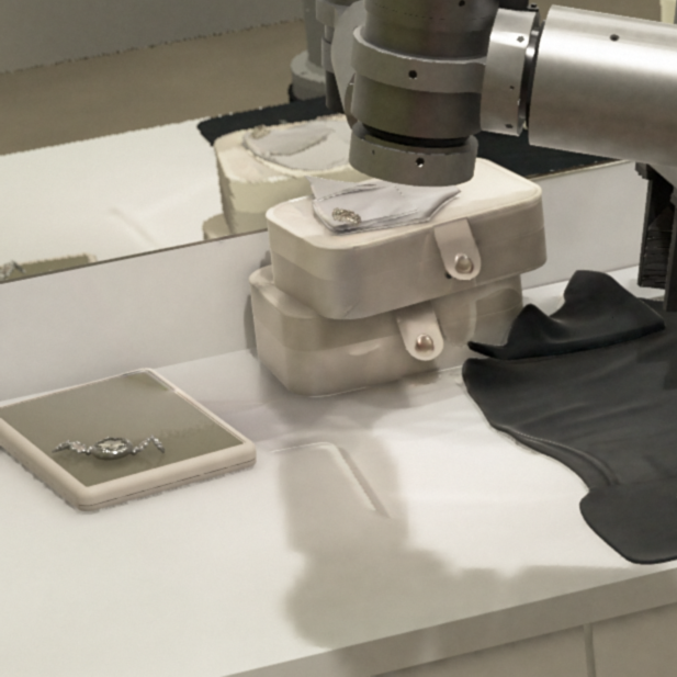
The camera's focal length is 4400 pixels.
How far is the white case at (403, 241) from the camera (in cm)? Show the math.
Physical size ≈ 20.0 cm
Edge pixels: (272, 270), (543, 211)
Size in the image = sqrt((543 - 272)^2 + (270 - 211)^2) = 277 px
Depth = focal length * physical size / size in the image = 4400 * 20.0 / 277 = 317.7 cm
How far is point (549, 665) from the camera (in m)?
2.833
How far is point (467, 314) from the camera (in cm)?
317.7
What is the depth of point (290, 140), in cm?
322.1
